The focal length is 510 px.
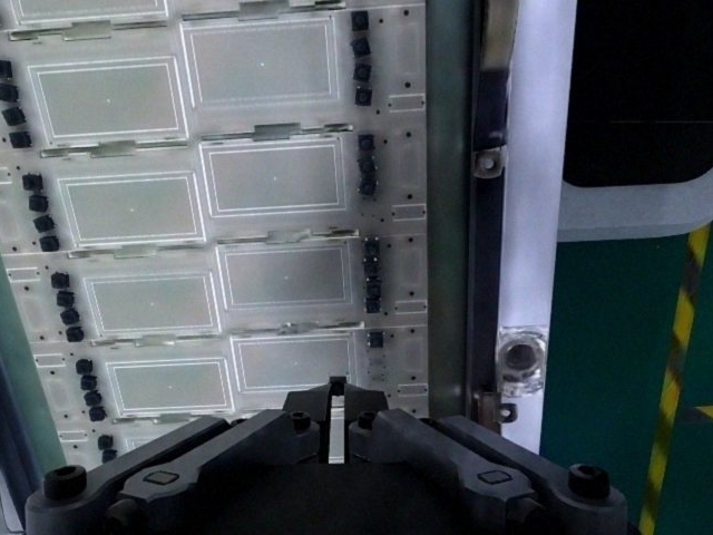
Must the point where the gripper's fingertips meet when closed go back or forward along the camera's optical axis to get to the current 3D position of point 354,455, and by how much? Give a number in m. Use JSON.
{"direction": "back", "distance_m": 0.071}

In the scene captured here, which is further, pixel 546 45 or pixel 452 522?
pixel 546 45

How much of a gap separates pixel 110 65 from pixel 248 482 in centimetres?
17.2

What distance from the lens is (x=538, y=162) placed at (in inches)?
8.01

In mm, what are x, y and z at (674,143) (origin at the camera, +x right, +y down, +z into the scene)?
(399, -156, 645)

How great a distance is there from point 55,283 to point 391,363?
0.15 m

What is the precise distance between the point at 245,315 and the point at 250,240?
36 millimetres

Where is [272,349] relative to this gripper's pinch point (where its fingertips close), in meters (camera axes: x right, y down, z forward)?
(-0.033, -0.008, 0.046)

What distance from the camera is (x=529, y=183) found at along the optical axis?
0.21 metres

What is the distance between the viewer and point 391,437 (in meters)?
0.10

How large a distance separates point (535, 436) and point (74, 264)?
0.755ft

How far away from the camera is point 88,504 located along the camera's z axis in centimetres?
7.1

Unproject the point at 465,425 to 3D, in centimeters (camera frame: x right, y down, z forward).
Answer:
(2.2, 3.2, 10.2)

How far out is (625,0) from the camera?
0.49 m

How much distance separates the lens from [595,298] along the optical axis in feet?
3.38

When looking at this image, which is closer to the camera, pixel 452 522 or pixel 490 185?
pixel 452 522

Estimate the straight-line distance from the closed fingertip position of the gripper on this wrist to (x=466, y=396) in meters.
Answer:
0.08

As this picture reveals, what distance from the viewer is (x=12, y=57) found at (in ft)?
0.63

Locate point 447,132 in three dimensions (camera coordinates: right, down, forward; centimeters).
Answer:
(3.6, -5.4, 20.4)

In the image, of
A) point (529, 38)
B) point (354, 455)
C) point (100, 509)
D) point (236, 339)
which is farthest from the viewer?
point (236, 339)

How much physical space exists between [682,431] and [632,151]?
31.82 inches

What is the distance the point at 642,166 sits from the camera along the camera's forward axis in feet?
2.15

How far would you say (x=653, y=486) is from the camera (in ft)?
3.93

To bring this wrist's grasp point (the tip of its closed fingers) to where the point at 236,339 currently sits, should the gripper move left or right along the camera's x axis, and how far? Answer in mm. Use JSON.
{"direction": "left", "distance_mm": 49}

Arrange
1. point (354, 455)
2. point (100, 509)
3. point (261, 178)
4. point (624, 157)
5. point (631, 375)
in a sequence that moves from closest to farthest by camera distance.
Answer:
point (100, 509) < point (354, 455) < point (261, 178) < point (624, 157) < point (631, 375)

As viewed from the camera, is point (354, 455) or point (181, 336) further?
point (181, 336)

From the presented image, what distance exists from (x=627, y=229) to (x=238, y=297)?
64.2 cm
